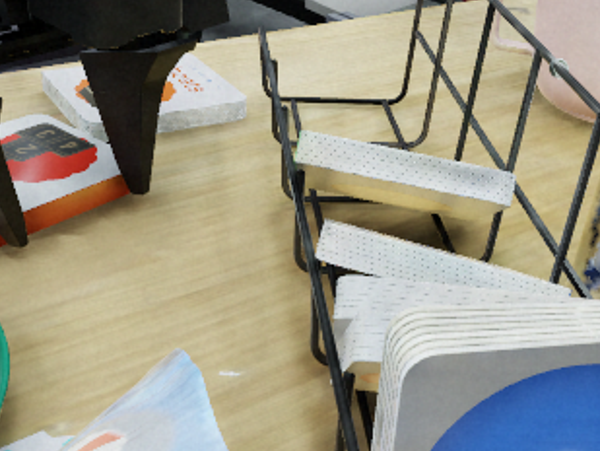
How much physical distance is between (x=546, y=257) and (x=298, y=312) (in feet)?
0.432

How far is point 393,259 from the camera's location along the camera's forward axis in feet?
1.028

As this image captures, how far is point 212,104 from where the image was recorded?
55.2 centimetres

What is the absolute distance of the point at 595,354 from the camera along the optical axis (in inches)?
8.29

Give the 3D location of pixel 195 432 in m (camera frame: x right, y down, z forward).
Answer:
(-0.023, 0.046, 0.210)

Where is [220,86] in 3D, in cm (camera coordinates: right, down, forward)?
(-4.8, -8.6, 57.7)

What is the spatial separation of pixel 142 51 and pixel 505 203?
7.21 inches

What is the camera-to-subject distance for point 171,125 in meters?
0.542

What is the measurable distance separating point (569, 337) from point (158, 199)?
0.977 ft

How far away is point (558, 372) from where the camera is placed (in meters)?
0.211

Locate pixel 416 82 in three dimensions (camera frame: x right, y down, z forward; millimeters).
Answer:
(82, -100, 640)

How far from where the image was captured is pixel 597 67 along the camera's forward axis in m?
0.555

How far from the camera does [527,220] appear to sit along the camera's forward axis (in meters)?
0.473

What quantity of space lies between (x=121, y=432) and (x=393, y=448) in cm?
6.4

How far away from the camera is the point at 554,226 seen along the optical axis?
46.9 centimetres

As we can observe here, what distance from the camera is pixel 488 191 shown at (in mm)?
366
